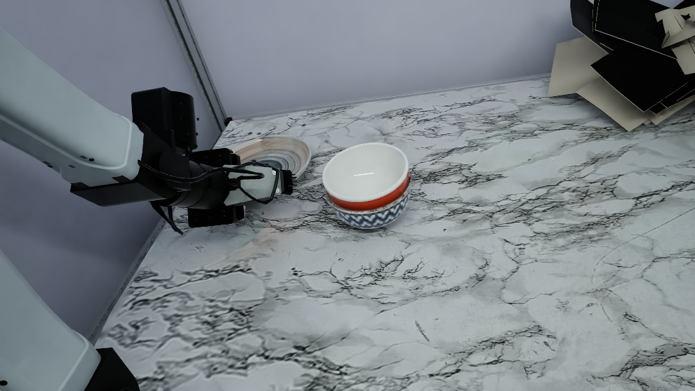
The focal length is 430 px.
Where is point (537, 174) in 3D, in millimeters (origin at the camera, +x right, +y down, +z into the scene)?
(279, -31, 633)

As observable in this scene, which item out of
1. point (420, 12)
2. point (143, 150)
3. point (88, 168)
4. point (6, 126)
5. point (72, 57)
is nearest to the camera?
point (6, 126)

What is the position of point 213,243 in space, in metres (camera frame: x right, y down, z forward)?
(-0.201, 0.072, 0.652)

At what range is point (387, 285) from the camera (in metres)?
0.52

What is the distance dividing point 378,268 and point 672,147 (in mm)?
468

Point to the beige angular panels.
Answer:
(657,56)

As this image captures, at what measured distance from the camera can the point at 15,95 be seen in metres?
0.28

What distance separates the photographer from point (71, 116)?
1.053ft

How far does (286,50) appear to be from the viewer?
92.9 cm

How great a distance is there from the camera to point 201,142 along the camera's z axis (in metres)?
0.97

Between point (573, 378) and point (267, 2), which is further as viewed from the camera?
point (267, 2)

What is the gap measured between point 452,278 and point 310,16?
2.049ft

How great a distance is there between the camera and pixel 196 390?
46.0cm

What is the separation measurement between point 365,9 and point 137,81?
45.3 cm

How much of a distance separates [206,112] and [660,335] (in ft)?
3.03

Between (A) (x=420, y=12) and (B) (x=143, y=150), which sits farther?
(A) (x=420, y=12)

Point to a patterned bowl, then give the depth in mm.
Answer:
(366, 217), 553 mm

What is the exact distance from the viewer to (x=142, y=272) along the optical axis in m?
0.63

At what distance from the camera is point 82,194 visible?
1.284 feet
